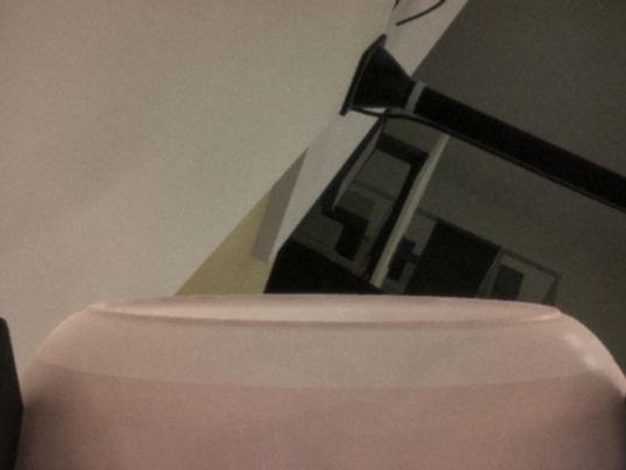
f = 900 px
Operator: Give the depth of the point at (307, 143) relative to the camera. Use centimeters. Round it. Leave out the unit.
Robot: 74
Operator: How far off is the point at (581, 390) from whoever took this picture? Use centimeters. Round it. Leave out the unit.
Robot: 12
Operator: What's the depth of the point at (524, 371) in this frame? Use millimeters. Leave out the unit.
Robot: 116
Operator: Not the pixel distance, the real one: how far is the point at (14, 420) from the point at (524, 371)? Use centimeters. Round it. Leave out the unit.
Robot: 7
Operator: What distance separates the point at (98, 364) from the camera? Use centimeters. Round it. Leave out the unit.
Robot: 12
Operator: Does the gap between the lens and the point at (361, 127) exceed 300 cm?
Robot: nope
